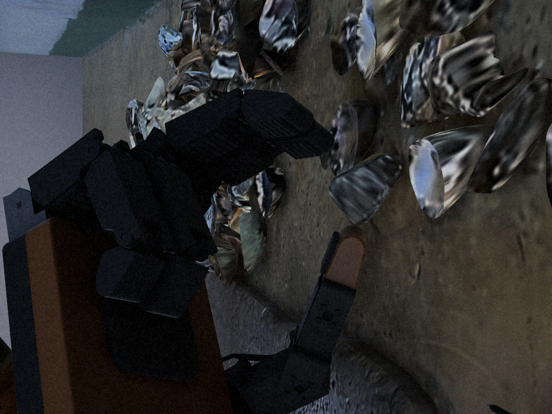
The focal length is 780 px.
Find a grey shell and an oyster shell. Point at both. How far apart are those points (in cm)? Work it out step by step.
Grey shell: pixel (365, 183), depth ≈ 43.6 cm
Oyster shell: pixel (504, 150), depth ≈ 33.2 cm
Offset across the image ≈ 4.8 cm
Depth offset = 43.6 − 33.2 = 10.4 cm
Straight-line distance = √(offset across the image² + depth offset²) = √(4.8² + 10.4²) = 11.5 cm
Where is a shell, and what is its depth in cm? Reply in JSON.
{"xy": [191, 81], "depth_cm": 77.1}
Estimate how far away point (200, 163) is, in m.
0.46
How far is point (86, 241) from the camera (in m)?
0.39
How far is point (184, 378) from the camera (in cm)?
40.7
